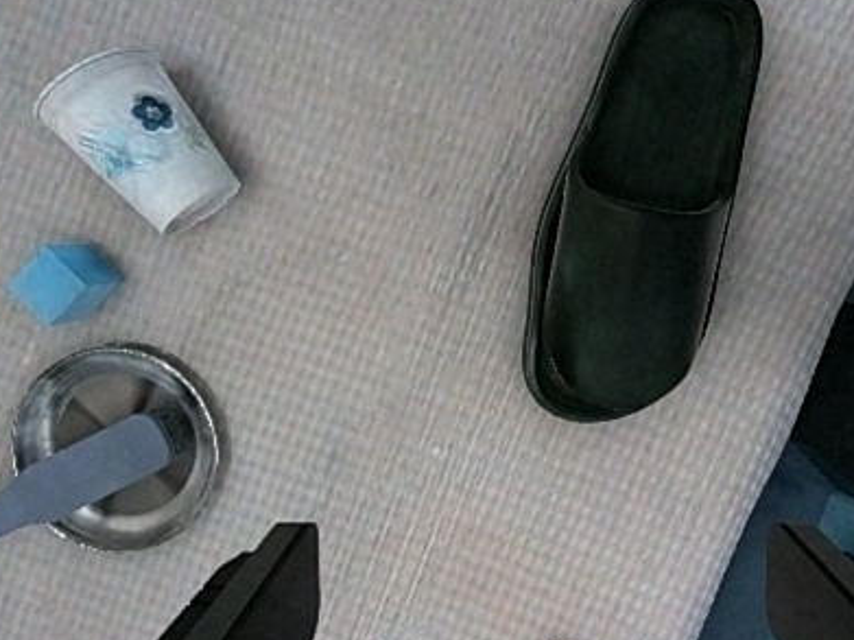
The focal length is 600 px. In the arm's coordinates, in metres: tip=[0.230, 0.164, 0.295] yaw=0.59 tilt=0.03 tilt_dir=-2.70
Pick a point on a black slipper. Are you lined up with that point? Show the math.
Black slipper: pixel (627, 287)
Going straight down, the gripper lands at: (529, 335)
Error right in the image: about 0.050 m
Error up in the image: about 0.034 m
Image right, in the arm's axes = (cos(yaw), sin(yaw)) = (cos(0.59), sin(0.59)) = (0.831, 0.556)
Image up, in the arm's axes = (-sin(yaw), cos(yaw)) = (-0.556, 0.831)
Move = error right * image right + error up * image up = 0.050 * (0.831, 0.556) + 0.034 * (-0.556, 0.831) = (0.023, 0.056) m
New position = tip + move = (0.230, 0.164) + (0.023, 0.056) = (0.253, 0.220) m
Length of the move = sqrt(0.023^2 + 0.056^2) = 0.061 m
Lined up (within 0.02 m)? 0.061 >= 0.02, so no
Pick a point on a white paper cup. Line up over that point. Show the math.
White paper cup: pixel (136, 110)
Going straight down, the gripper lands at: (529, 335)
Error right in the image: about -0.216 m
Error up in the image: about 0.130 m
Image right, in the arm's axes = (cos(yaw), sin(yaw)) = (cos(0.59), sin(0.59)) = (0.831, 0.556)
Image up, in the arm's axes = (-sin(yaw), cos(yaw)) = (-0.556, 0.831)
Move = error right * image right + error up * image up = -0.216 * (0.831, 0.556) + 0.130 * (-0.556, 0.831) = (-0.252, -0.012) m
New position = tip + move = (0.230, 0.164) + (-0.252, -0.012) = (-0.022, 0.152) m
Length of the move = sqrt((-0.252)^2 + (-0.012)^2) = 0.252 m
Lined up already (within 0.02 m)? 0.252 >= 0.02, so no
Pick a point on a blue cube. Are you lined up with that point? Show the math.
Blue cube: pixel (88, 282)
Going straight down, the gripper lands at: (529, 335)
Error right in the image: about -0.267 m
Error up in the image: about 0.032 m
Image right, in the arm's axes = (cos(yaw), sin(yaw)) = (cos(0.59), sin(0.59)) = (0.831, 0.556)
Image up, in the arm's axes = (-sin(yaw), cos(yaw)) = (-0.556, 0.831)
Move = error right * image right + error up * image up = -0.267 * (0.831, 0.556) + 0.032 * (-0.556, 0.831) = (-0.240, -0.122) m
New position = tip + move = (0.230, 0.164) + (-0.240, -0.122) = (-0.010, 0.042) m
Length of the move = sqrt((-0.240)^2 + (-0.122)^2) = 0.269 m
Lined up (within 0.02 m)? 0.269 >= 0.02, so no
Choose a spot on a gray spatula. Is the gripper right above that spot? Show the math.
Gray spatula: pixel (62, 483)
Going straight down, the gripper lands at: (529, 335)
Error right in the image: about -0.289 m
Error up in the image: about -0.092 m
Image right, in the arm's axes = (cos(yaw), sin(yaw)) = (cos(0.59), sin(0.59)) = (0.831, 0.556)
Image up, in the arm's axes = (-sin(yaw), cos(yaw)) = (-0.556, 0.831)
Move = error right * image right + error up * image up = -0.289 * (0.831, 0.556) + (-0.092) * (-0.556, 0.831) = (-0.189, -0.237) m
New position = tip + move = (0.230, 0.164) + (-0.189, -0.237) = (0.041, -0.073) m
Length of the move = sqrt((-0.189)^2 + (-0.237)^2) = 0.303 m
Lined up (within 0.02 m)? 0.303 >= 0.02, so no
